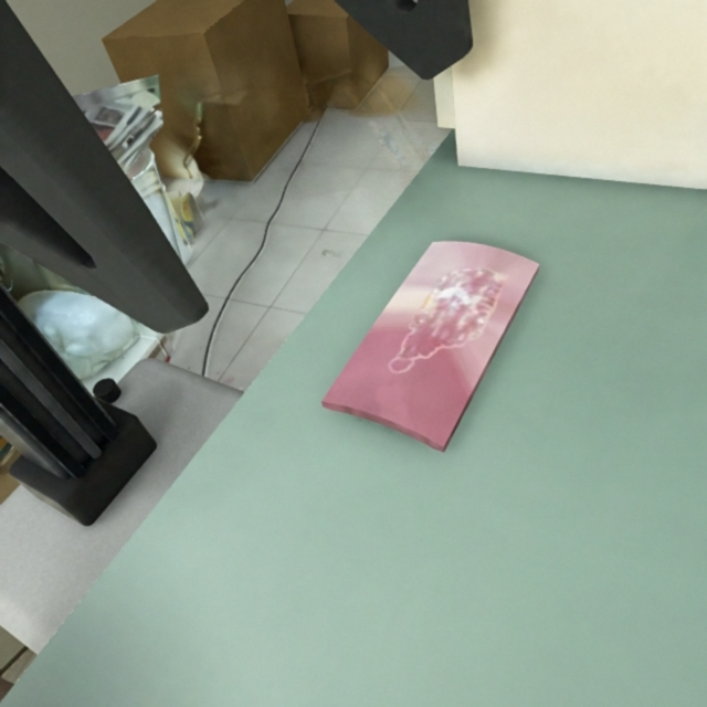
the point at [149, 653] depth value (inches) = 4.3
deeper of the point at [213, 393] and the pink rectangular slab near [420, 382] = point at [213, 393]
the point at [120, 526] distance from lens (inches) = 33.6
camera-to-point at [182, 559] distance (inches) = 4.8
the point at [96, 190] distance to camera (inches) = 2.7
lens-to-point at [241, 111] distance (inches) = 66.8
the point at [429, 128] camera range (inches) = 72.9
